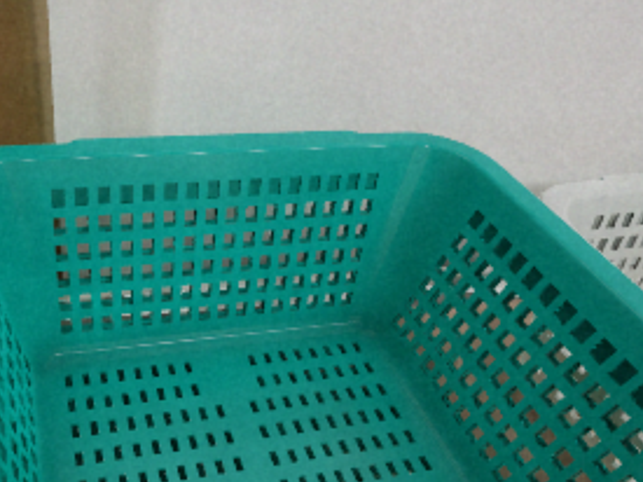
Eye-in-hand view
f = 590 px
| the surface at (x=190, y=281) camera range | 29.9 centimetres |
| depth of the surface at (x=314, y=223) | 31.9 centimetres |
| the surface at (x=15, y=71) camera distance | 32.8 centimetres |
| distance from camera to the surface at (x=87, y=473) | 23.3 centimetres |
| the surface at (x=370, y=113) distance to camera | 44.4 centimetres |
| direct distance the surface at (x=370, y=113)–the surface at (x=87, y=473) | 31.0 centimetres |
